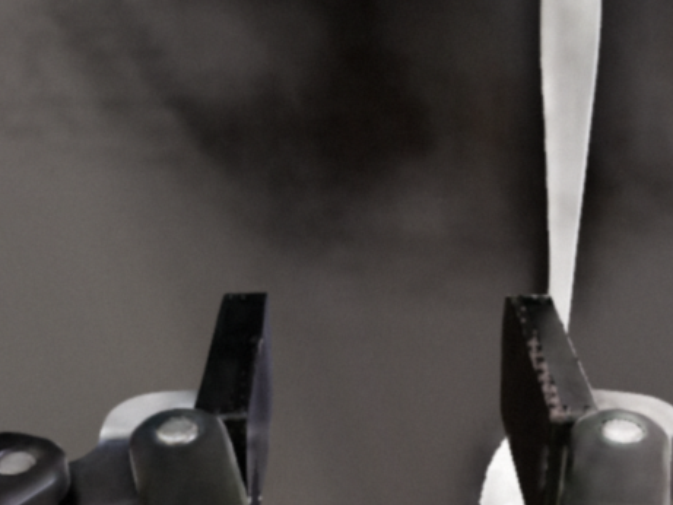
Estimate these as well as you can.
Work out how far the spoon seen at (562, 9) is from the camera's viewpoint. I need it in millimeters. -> Depth: 263 mm.
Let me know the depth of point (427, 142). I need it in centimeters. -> It's roughly 27.6 cm from the lens.
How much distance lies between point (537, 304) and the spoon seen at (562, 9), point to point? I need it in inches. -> Just about 4.5 in.
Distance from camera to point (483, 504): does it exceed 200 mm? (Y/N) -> Y.
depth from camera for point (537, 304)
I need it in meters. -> That's 0.171 m.
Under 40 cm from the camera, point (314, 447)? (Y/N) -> Y.
